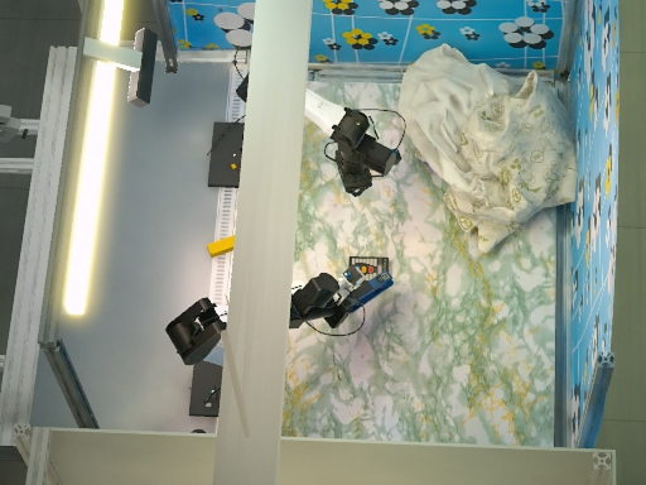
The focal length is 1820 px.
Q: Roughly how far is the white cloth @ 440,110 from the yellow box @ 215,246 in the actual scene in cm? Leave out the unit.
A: 65
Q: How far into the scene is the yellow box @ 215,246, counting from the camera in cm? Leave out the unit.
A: 445
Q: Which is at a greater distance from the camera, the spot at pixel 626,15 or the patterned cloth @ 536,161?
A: spot at pixel 626,15
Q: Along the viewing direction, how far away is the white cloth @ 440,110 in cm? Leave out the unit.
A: 450
